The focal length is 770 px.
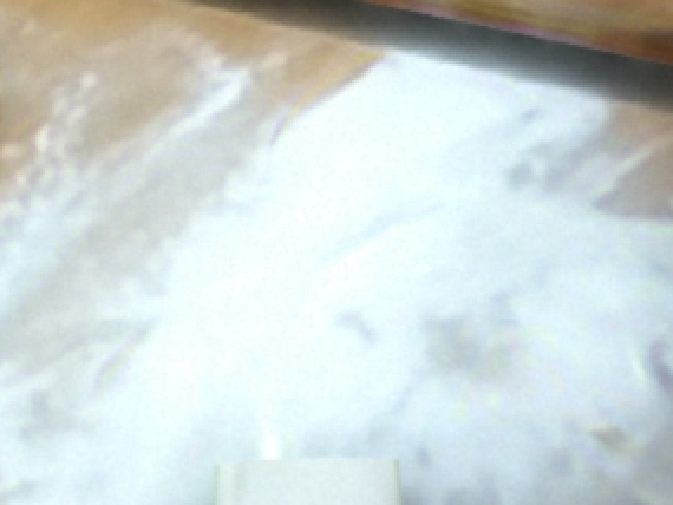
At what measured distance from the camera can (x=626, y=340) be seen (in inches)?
5.03

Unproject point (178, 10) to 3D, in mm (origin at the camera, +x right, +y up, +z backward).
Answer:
(-34, 52, -169)

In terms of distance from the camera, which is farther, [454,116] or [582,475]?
[454,116]

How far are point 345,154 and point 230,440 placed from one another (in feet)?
0.191

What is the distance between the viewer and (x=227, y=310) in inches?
5.50

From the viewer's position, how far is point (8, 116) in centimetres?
16.4

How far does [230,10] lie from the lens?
0.550ft

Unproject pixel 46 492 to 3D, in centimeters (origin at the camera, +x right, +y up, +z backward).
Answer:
(-5.1, -4.2, -13.0)

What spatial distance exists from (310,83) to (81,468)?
86mm

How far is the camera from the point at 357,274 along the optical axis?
139 mm

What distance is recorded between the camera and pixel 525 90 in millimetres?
150

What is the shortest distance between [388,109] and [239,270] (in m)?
0.043

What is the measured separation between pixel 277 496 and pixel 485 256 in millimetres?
59

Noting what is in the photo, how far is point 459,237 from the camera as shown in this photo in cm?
13.9

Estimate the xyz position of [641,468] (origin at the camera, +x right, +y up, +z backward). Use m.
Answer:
(0.047, -0.034, -0.119)

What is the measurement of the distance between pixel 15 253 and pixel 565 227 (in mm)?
105

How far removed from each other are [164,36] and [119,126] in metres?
0.023

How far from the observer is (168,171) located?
0.503 ft

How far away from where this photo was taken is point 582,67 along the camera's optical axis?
5.91 inches
